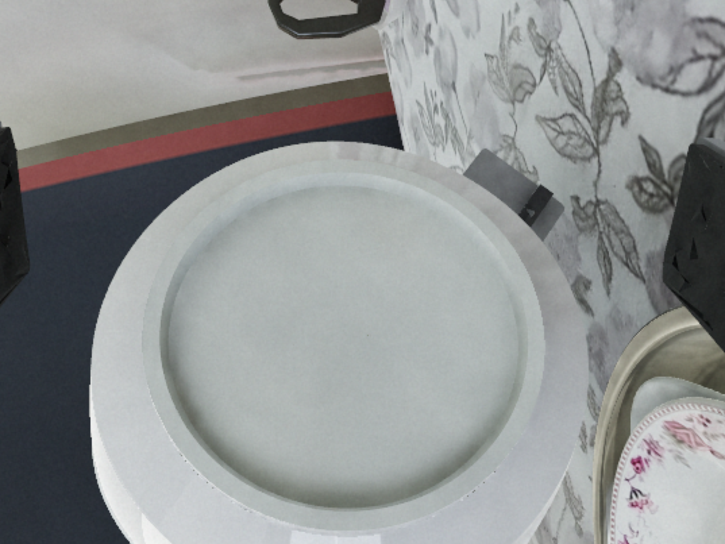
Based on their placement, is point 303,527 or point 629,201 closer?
point 303,527

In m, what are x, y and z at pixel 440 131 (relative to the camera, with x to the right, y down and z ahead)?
(0.065, -0.115, 0.564)

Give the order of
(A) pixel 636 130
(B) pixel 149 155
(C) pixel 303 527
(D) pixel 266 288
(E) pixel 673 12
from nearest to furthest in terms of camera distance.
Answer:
(C) pixel 303 527, (D) pixel 266 288, (E) pixel 673 12, (A) pixel 636 130, (B) pixel 149 155

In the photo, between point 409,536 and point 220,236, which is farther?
point 220,236

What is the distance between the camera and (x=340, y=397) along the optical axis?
0.113m

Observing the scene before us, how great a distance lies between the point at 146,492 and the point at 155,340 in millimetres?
25

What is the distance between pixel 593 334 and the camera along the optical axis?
33.8 centimetres

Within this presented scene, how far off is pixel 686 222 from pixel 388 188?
0.188 feet

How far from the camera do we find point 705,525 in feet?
0.701

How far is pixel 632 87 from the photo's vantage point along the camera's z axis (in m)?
0.249

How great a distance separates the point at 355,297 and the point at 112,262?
794 millimetres

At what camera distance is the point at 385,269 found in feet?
0.408

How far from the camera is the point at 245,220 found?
12.7 centimetres

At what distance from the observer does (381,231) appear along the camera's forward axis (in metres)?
0.128

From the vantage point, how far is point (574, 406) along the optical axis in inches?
4.68

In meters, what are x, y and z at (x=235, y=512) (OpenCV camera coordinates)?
(-0.019, 0.037, 0.103)

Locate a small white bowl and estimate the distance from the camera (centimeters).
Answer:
(296, 311), 11.9 centimeters

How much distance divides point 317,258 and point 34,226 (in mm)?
826
